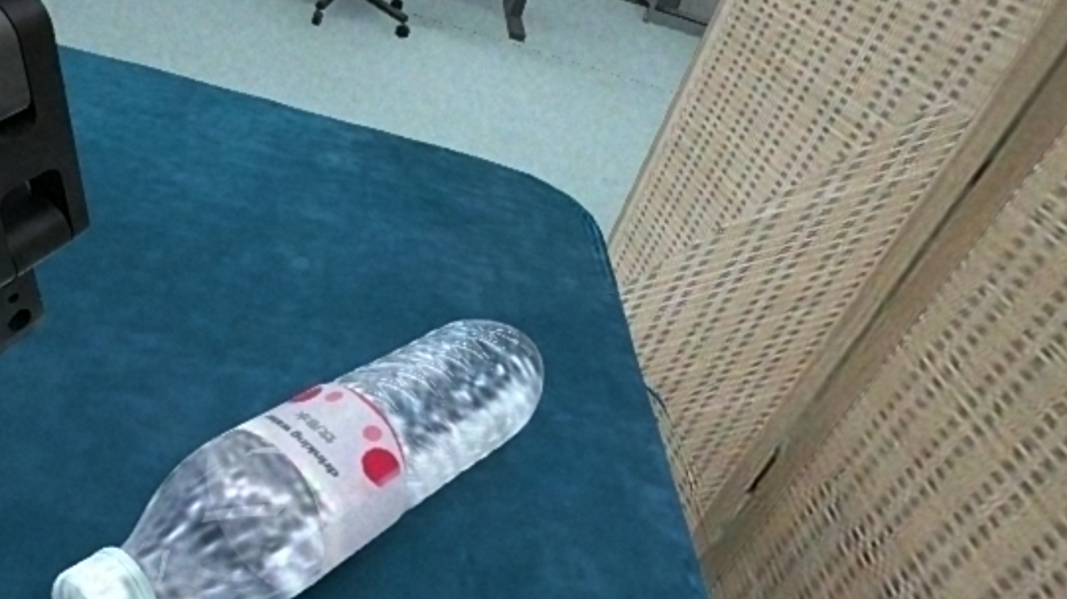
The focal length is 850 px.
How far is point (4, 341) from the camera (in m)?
0.211
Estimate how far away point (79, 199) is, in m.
0.182
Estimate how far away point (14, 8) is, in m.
0.148
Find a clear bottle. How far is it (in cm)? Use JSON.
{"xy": [423, 404], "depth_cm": 33.8}
